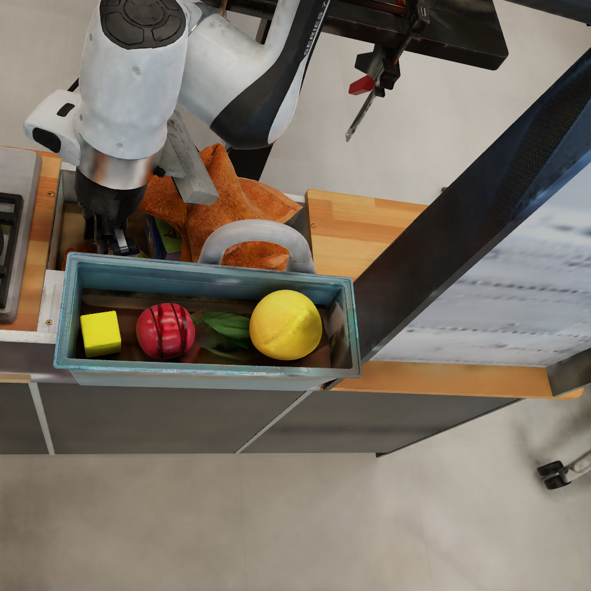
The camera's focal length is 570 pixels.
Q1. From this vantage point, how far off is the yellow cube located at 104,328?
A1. 18.9 inches

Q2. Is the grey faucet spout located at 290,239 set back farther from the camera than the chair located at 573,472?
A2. no

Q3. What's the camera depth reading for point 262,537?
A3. 45.0 inches

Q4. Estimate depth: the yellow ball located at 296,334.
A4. 19.6 inches

